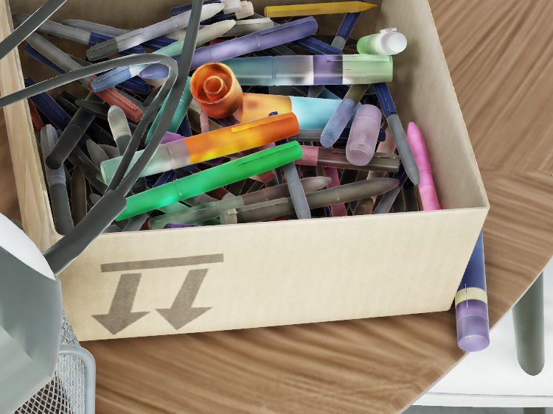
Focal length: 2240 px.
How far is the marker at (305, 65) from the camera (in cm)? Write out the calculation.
True span ≈ 1.7 cm
Opposite edges: (305, 55), (305, 84)
Span in pixels = 84 − 55 = 29 px
Distance from the camera = focal length × true span ÷ span in pixels = 2240 × 1.7 ÷ 29 = 131.3 cm
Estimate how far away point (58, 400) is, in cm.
121.2
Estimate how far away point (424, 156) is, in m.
1.268
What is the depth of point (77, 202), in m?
1.247
